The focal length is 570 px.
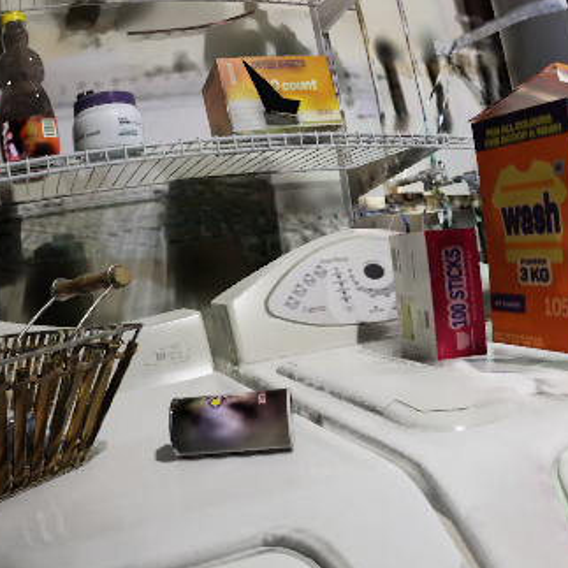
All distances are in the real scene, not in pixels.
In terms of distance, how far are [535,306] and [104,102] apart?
1.960ft

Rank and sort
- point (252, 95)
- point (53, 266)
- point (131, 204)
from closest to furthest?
point (252, 95)
point (53, 266)
point (131, 204)

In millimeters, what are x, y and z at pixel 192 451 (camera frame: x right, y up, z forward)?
(-65, -120, 392)

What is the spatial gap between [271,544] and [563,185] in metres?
0.481

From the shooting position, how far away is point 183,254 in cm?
107.6

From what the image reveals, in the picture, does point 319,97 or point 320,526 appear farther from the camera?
point 319,97

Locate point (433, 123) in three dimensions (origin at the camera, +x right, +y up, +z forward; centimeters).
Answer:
(37.0, 39.9, 134.6)

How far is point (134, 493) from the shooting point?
33.6cm

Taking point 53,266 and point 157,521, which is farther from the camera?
point 53,266

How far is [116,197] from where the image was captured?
40.30 inches

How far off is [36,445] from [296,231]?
0.879 meters

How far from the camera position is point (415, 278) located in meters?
0.647

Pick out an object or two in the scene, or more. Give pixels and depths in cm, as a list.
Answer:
- dark cylindrical container (210, 419): 38.7 cm
- yellow capped bottle (29, 111): 67.1 cm

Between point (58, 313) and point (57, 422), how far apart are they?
661 millimetres

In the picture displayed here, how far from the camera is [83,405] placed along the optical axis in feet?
1.257

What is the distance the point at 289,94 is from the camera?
855 millimetres

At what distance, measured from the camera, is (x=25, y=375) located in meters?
0.329

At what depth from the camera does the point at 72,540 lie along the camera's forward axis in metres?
0.266
